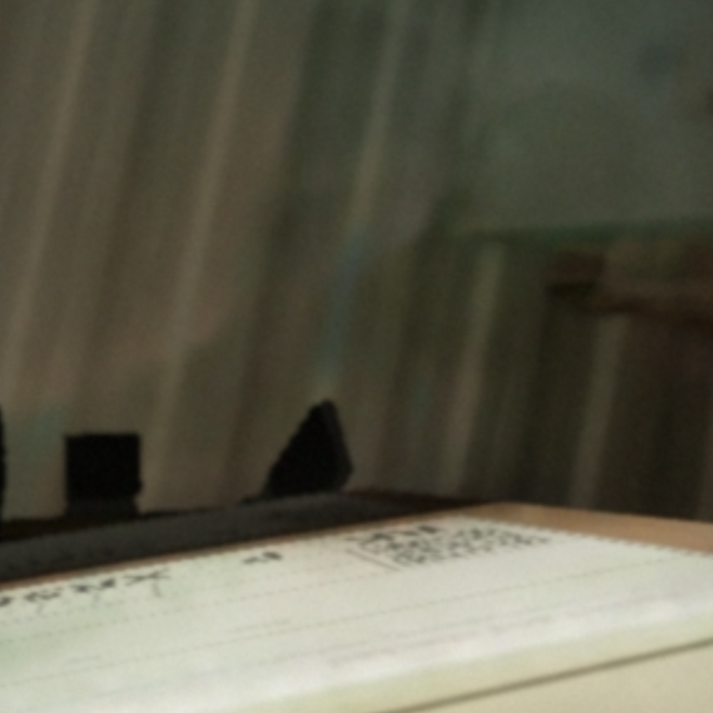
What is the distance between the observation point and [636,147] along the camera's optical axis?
0.18m

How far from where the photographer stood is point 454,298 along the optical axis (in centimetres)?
16.6

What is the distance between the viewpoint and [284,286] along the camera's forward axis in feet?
0.52

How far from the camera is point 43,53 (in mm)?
150

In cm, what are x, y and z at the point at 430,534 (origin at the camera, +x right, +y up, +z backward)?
(1.1, -2.8, -13.1)

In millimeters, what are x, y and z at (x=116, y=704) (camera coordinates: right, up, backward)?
(-18, -26, -59)

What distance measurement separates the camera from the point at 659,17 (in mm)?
187

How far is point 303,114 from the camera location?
162mm

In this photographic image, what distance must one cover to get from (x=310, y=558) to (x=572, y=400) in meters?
0.07

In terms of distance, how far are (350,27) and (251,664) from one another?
133 millimetres

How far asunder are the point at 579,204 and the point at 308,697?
136 millimetres

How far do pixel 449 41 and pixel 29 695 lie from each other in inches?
5.75

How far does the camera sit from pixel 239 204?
157 millimetres

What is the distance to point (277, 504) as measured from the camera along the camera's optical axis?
0.15m

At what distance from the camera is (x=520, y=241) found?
172 millimetres

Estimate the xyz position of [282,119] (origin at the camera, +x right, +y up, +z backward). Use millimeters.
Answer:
(-15, 43, -161)
